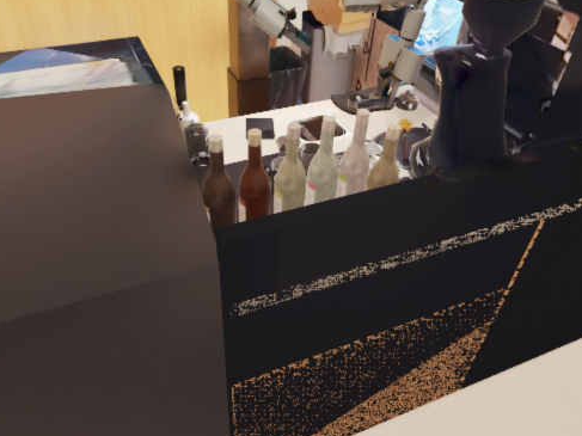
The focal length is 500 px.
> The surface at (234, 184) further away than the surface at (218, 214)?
Yes
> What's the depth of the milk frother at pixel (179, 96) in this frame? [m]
Depth: 1.22 m.
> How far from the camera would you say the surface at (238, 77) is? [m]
1.83 m.
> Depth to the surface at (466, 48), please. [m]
1.15 m or so.
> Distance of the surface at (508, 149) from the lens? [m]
1.38 m.
